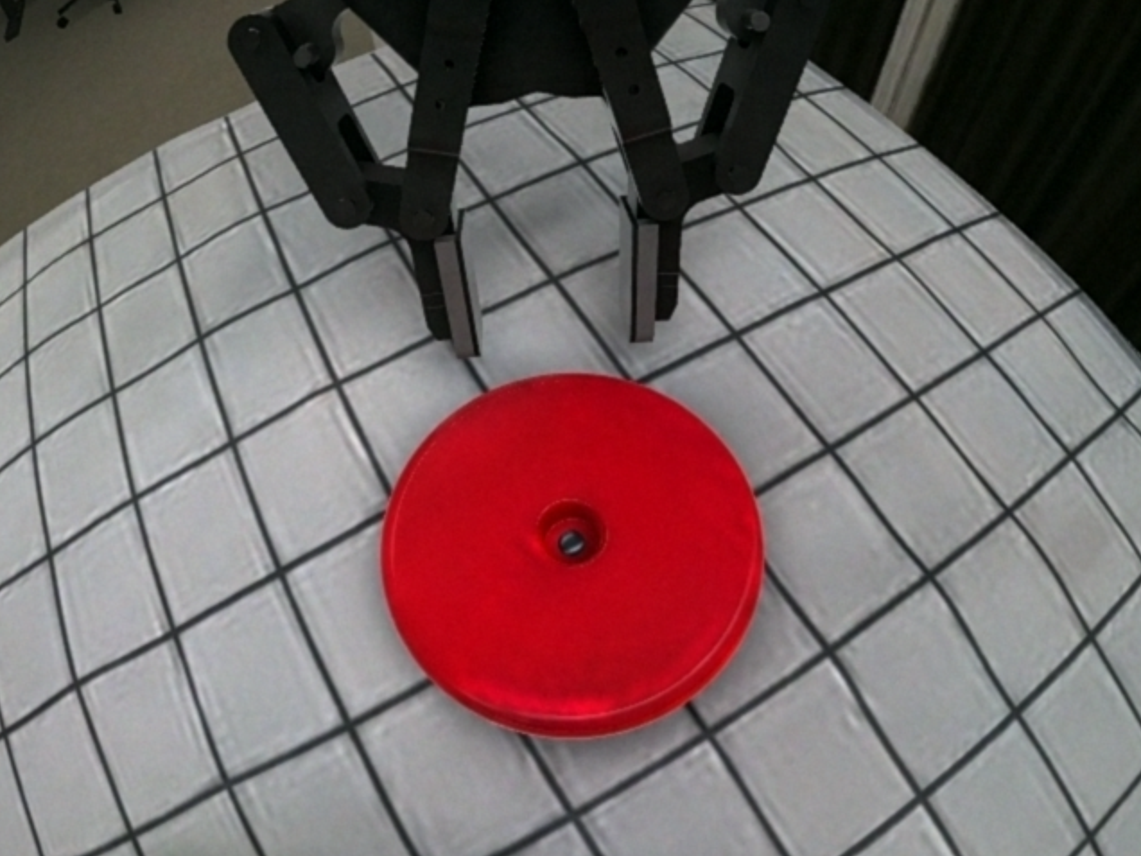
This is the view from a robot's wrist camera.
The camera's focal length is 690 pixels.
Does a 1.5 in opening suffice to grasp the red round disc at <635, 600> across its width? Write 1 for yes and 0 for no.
0

